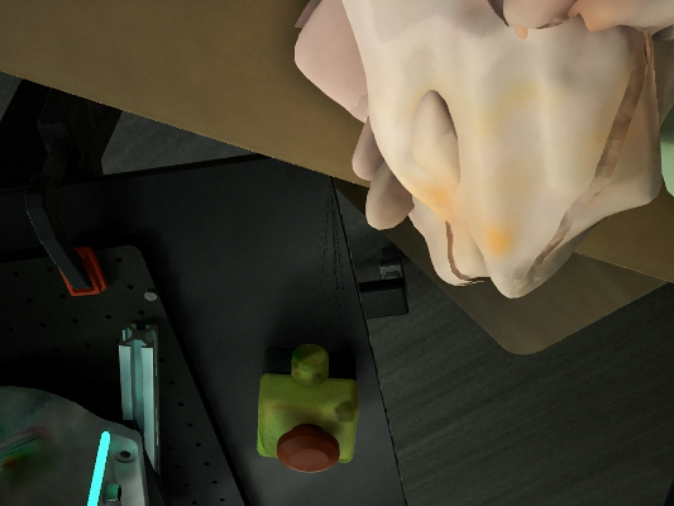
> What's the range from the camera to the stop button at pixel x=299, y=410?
About 27.3 inches
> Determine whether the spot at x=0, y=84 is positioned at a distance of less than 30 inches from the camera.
No
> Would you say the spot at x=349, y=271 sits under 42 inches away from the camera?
Yes
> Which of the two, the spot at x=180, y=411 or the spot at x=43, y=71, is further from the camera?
The spot at x=180, y=411
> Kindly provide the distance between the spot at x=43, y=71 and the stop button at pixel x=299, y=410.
About 14.1 inches
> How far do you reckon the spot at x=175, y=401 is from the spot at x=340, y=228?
About 8.3 inches
